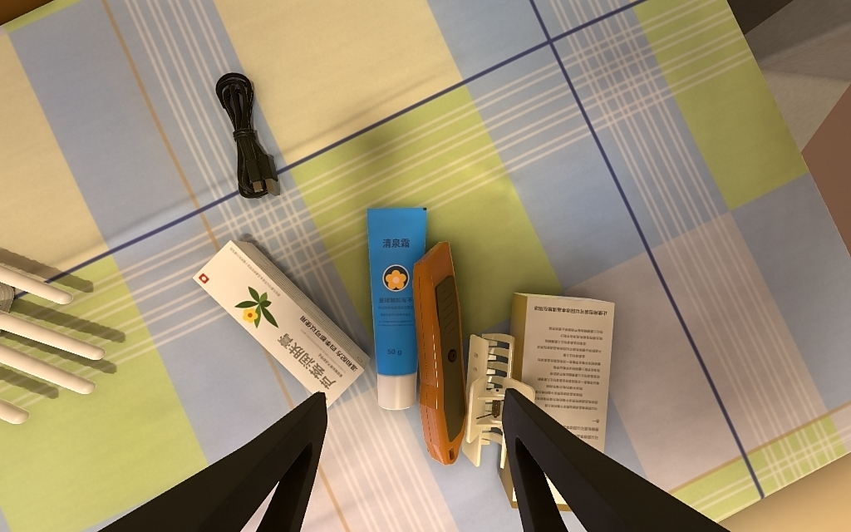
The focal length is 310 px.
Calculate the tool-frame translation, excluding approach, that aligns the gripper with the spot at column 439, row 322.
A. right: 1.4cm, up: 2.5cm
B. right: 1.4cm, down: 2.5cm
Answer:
B. right: 1.4cm, down: 2.5cm
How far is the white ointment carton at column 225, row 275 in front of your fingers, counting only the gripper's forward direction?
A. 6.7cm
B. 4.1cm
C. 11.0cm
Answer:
C. 11.0cm
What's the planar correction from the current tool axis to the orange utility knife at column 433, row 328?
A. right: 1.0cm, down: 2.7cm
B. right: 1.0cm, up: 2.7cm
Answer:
A. right: 1.0cm, down: 2.7cm
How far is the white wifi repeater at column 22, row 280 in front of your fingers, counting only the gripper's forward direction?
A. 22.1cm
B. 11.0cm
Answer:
B. 11.0cm
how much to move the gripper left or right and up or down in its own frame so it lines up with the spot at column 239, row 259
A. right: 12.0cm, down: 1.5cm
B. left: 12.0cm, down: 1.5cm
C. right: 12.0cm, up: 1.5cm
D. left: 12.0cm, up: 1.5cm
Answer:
D. left: 12.0cm, up: 1.5cm
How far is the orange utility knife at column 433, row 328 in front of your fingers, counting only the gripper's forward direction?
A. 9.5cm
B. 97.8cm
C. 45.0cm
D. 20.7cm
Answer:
A. 9.5cm
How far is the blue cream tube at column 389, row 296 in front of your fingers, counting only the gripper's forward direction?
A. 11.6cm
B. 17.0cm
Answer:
A. 11.6cm
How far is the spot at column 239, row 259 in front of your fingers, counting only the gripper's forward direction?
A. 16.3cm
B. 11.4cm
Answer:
B. 11.4cm
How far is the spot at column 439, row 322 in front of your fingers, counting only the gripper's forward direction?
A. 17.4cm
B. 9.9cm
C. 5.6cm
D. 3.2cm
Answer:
B. 9.9cm
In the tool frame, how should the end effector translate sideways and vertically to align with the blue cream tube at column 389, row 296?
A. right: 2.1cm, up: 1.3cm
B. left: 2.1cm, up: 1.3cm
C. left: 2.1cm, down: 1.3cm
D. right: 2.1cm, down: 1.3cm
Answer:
C. left: 2.1cm, down: 1.3cm
